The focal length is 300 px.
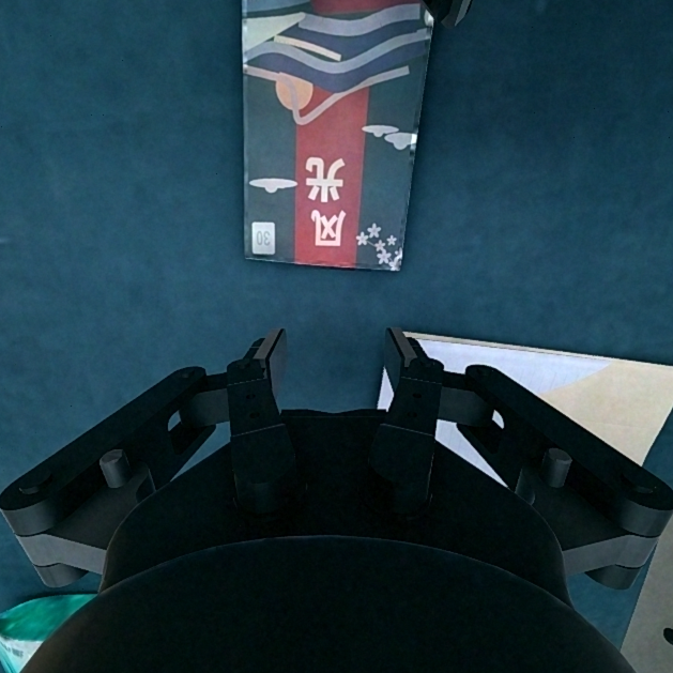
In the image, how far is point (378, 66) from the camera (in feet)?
0.514

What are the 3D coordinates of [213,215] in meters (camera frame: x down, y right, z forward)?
(-0.077, -0.078, 0.190)

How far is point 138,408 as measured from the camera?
8.7cm

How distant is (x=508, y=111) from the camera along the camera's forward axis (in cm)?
17.3

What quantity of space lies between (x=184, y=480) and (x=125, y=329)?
0.192 meters

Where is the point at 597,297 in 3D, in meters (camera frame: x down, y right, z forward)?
(-0.026, 0.175, 0.205)

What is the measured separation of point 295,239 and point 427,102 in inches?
4.22

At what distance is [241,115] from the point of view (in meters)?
0.174

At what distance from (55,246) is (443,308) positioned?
261 mm

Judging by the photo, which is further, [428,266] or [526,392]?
[428,266]

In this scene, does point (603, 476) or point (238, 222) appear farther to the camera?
point (238, 222)

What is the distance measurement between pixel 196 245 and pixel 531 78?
219mm

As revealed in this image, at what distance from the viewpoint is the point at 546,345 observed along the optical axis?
8.45 inches

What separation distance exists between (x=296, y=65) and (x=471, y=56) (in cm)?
9.6

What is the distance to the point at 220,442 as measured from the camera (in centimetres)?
24.0

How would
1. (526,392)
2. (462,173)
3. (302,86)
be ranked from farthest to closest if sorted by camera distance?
(462,173) → (302,86) → (526,392)

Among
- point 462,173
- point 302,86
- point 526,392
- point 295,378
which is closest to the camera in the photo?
point 526,392

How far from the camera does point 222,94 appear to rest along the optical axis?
17.1cm

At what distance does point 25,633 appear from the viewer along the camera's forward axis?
0.845 feet

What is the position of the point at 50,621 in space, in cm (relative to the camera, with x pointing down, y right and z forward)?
(25.3, -25.4, 26.7)

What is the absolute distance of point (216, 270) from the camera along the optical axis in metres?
0.200

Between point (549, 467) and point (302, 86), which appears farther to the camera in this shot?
point (302, 86)

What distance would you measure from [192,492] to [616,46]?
281 mm
